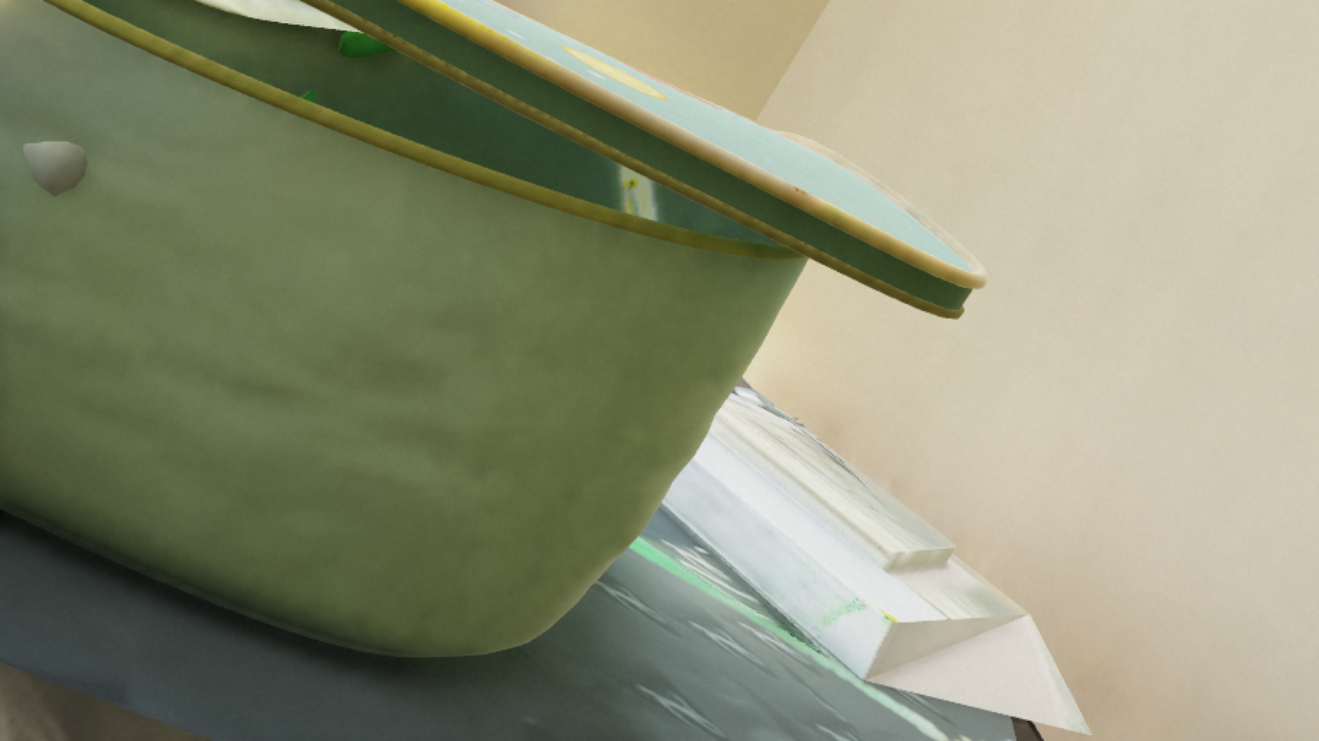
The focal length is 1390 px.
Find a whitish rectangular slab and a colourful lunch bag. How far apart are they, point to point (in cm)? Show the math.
Whitish rectangular slab: pixel (770, 447), depth: about 58.5 cm
Colourful lunch bag: pixel (548, 265), depth: about 28.9 cm
Gap in the image plane: about 9.1 cm
Depth gap = 58.5 - 28.9 = 29.6 cm
Straight-line distance = sqrt(gap in the image plane^2 + depth gap^2) = sqrt(9.1^2 + 29.6^2) = 31.0 cm
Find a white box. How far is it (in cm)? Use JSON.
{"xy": [902, 625], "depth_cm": 50.3}
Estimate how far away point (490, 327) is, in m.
0.289
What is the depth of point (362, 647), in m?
0.319
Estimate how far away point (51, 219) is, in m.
0.267
